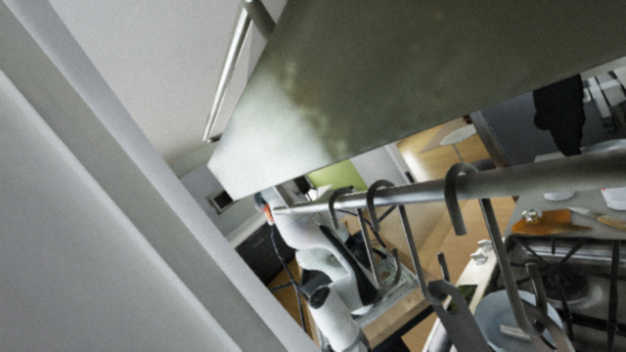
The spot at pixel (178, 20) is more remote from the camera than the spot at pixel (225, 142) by 1.144 meters.
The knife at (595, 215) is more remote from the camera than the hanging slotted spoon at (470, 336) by 0.671 meters.
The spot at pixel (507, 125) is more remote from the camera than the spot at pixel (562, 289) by 0.610 meters.
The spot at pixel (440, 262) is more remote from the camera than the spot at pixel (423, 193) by 0.039 meters.
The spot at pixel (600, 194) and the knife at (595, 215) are 0.138 meters apart.
